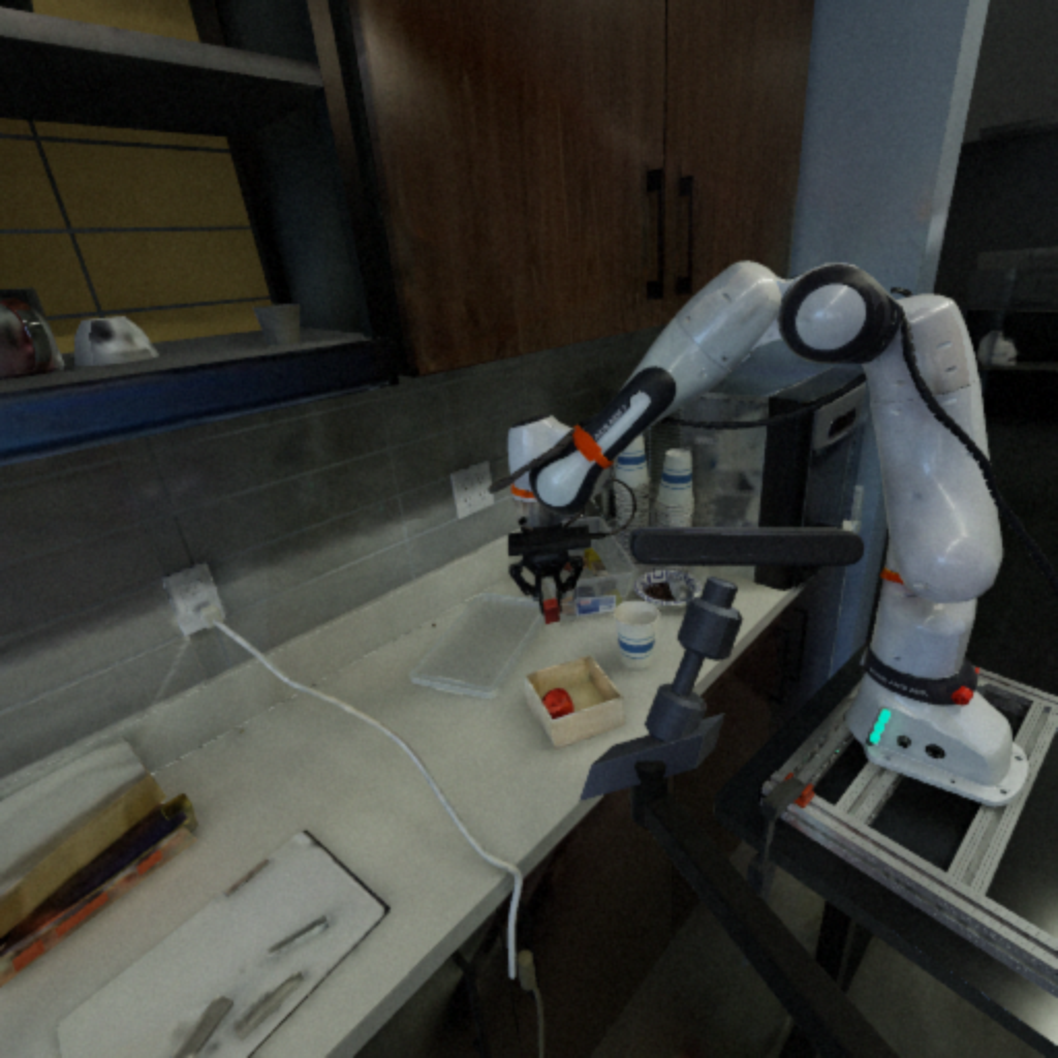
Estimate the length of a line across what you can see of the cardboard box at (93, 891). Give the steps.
Real size ≈ 5.7 cm
Edge pixels: (79, 872), (105, 906)
Size in the image = √((105 − 79)² + (906 − 872)²) = 43 px
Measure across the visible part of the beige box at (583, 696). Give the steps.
Real size ≈ 14.7 cm
Edge pixels: (535, 714), (615, 686)
Size in the image = √((615 − 535)² + (714 − 686)²) = 85 px
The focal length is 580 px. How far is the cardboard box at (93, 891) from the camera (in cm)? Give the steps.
Depth = focal length × real size / size in the image = 580 × 5.7 / 43 = 76.9 cm
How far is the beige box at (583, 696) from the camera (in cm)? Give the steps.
Depth = focal length × real size / size in the image = 580 × 14.7 / 85 = 100.3 cm
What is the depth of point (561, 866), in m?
0.91
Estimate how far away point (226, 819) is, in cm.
88.5
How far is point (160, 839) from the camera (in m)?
0.80
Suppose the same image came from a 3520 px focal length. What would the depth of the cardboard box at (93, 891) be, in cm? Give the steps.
Depth = focal length × real size / size in the image = 3520 × 5.7 / 43 = 466.6 cm
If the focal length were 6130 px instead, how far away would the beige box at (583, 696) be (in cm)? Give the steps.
Depth = focal length × real size / size in the image = 6130 × 14.7 / 85 = 1060.1 cm
